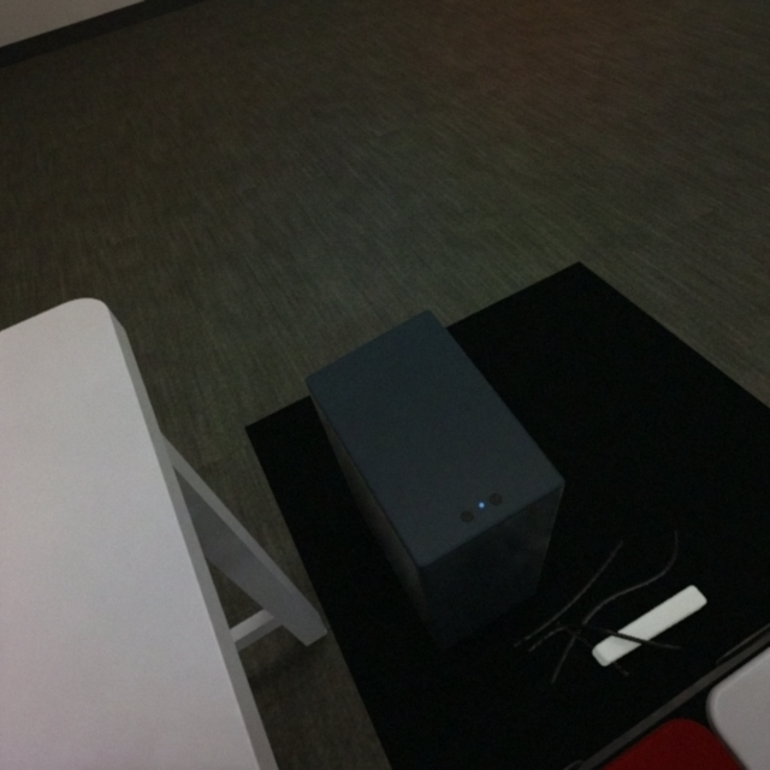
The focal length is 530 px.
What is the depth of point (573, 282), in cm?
135.7
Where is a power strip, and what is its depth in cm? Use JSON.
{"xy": [675, 605], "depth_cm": 84.4}
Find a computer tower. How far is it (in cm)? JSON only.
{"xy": [438, 416], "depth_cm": 67.3}
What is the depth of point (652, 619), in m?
0.837
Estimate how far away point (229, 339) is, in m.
1.405
